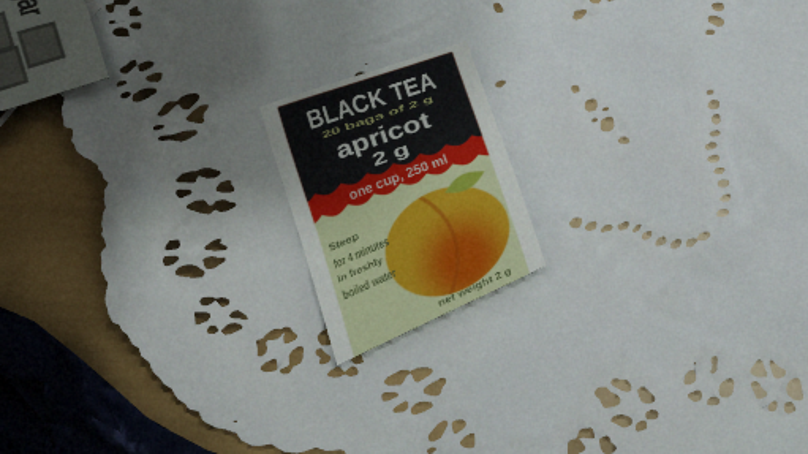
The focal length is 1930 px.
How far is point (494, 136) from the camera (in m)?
0.483
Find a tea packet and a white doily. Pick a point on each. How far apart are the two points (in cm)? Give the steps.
Tea packet: at (449, 209), depth ≈ 47.6 cm
White doily: at (544, 355), depth ≈ 46.9 cm
Difference in the image plane ≈ 4.2 cm
Depth difference = 47.6 - 46.9 = 0.7 cm
Total distance = √(difference in the image plane² + depth difference²) = √(4.2² + 0.7²) = 4.3 cm
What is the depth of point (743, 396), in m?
0.467
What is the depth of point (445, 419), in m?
0.463
